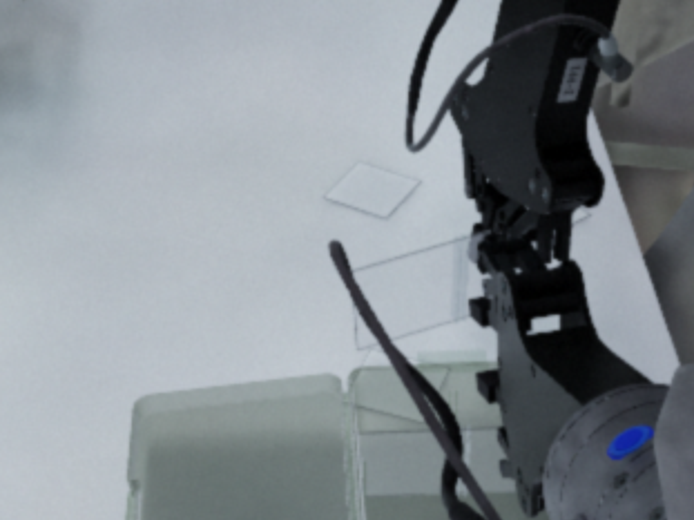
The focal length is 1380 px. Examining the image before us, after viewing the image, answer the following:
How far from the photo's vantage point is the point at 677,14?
1.778m

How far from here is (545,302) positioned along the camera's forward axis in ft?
1.539

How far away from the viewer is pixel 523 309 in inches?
18.40

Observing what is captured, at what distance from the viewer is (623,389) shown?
0.397 m

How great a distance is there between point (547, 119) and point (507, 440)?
0.449 ft

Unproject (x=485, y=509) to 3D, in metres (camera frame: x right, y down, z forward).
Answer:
(0.037, 0.066, 0.366)

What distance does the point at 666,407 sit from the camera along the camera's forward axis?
293 mm

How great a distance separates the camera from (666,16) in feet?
5.809

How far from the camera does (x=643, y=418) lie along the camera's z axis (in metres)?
0.375

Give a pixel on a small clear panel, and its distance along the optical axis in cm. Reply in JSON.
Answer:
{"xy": [362, 181], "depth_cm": 94.8}

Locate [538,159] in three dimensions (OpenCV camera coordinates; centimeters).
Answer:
(7.7, -4.0, 57.5)

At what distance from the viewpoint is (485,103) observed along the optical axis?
60.8 centimetres

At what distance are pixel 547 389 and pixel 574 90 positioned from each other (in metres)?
0.174

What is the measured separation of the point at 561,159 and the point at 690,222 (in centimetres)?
29.5
